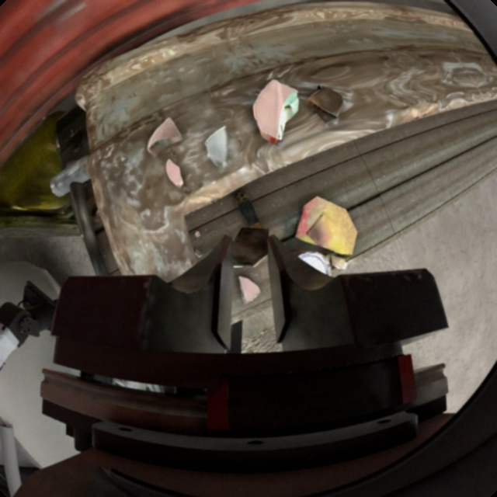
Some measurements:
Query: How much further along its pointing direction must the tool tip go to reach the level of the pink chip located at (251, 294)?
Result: about 0.074 m
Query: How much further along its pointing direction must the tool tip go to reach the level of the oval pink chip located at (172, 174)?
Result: about 0.095 m
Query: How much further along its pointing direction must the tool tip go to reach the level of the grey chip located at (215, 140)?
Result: about 0.120 m
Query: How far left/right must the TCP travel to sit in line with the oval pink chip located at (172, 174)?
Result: 0.072 m left
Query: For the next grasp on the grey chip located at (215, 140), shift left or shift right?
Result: left
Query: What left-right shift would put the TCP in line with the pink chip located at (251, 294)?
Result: 0.007 m right
